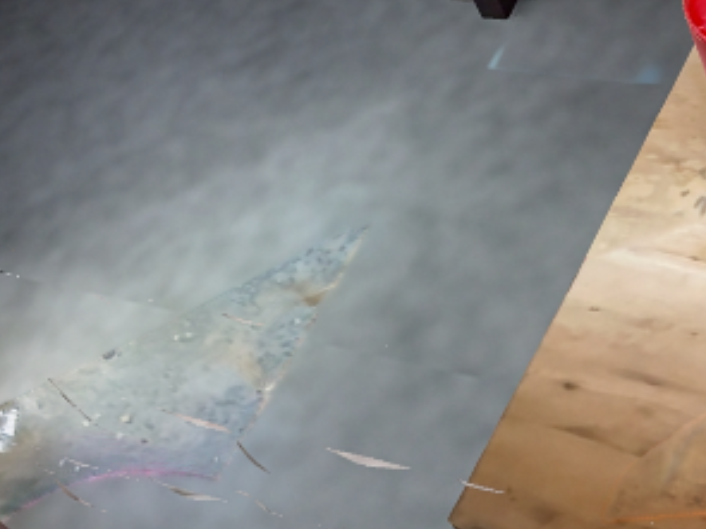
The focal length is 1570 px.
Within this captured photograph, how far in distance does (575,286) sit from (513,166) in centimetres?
115.5

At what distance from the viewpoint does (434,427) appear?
1932 mm

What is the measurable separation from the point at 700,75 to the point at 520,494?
331 millimetres

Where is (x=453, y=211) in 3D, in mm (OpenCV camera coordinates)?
(137, -72, 2136)

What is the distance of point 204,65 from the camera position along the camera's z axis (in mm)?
2556

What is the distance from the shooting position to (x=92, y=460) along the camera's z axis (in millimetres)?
2140

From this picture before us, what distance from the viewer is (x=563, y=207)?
205.8 centimetres

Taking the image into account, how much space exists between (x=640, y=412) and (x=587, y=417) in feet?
0.108

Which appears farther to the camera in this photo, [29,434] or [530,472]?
[29,434]

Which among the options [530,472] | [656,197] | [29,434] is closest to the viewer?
[530,472]

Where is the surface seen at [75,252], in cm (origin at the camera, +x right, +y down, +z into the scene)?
(-41.7, -1.7, 241.2)

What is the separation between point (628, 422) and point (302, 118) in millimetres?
1513

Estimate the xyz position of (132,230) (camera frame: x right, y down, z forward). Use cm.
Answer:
(-32.8, -5.0, 238.7)

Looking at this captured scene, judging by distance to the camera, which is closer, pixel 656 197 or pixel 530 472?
pixel 530 472

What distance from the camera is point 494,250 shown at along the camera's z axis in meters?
2.064

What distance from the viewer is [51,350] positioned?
2303 millimetres

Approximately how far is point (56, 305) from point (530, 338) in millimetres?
774

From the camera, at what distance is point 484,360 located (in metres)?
1.961

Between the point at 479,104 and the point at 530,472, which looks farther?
the point at 479,104

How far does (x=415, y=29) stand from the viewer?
2.396 meters

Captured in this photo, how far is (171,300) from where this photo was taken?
2.263 m

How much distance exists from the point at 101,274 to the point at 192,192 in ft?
0.592

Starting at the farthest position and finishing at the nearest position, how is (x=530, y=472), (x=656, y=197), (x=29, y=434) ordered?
(x=29, y=434) → (x=656, y=197) → (x=530, y=472)
